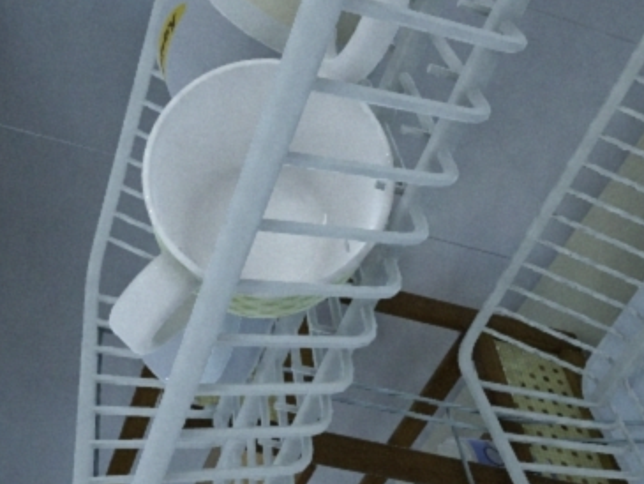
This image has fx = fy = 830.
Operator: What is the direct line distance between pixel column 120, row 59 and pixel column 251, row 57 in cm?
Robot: 34.9 cm
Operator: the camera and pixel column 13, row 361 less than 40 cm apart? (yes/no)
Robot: No
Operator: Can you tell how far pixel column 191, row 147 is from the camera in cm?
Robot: 31.9 cm
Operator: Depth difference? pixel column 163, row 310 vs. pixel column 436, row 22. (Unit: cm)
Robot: 5.5 cm
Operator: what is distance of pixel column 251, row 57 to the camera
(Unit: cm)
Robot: 36.9 cm
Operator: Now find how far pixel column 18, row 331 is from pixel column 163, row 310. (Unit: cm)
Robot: 65.5 cm
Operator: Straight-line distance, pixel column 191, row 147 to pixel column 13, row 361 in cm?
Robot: 65.6 cm
